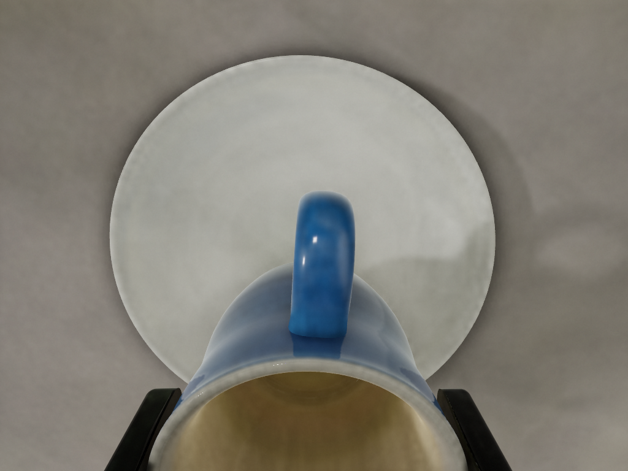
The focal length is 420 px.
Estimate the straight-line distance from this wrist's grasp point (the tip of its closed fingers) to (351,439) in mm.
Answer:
26

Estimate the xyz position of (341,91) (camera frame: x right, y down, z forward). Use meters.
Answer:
(0.009, -0.048, 0.141)

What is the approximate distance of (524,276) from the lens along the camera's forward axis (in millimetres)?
173

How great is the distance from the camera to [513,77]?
0.498 feet

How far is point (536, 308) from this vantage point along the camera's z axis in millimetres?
177

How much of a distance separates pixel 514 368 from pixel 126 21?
206 mm

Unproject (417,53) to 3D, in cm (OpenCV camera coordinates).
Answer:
(3.7, -6.4, 15.0)

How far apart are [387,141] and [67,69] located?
118mm

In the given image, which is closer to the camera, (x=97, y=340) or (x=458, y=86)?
(x=458, y=86)

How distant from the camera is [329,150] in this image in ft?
0.501

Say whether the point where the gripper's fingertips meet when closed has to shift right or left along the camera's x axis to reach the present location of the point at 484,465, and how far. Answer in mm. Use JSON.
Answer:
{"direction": "right", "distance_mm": 33}

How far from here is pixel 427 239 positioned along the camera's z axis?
160mm

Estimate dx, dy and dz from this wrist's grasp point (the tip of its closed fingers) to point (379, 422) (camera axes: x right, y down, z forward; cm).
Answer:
(2.0, 1.0, 1.2)

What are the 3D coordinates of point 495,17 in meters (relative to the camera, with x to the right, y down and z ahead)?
(0.063, -0.075, 0.146)

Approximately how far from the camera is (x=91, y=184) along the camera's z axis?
0.165 m

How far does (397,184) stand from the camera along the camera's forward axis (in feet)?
0.509

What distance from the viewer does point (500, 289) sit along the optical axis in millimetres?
175

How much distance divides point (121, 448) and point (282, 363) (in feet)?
0.126

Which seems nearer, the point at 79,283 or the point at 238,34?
the point at 238,34

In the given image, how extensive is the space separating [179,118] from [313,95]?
1.79 inches

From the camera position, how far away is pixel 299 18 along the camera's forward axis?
147mm

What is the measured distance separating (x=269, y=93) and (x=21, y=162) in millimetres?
102

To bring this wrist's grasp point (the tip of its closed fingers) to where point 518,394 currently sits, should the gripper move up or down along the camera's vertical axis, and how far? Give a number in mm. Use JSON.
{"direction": "down", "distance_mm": 27}

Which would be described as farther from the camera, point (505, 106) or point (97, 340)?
point (97, 340)

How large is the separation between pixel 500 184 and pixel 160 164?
0.126 metres
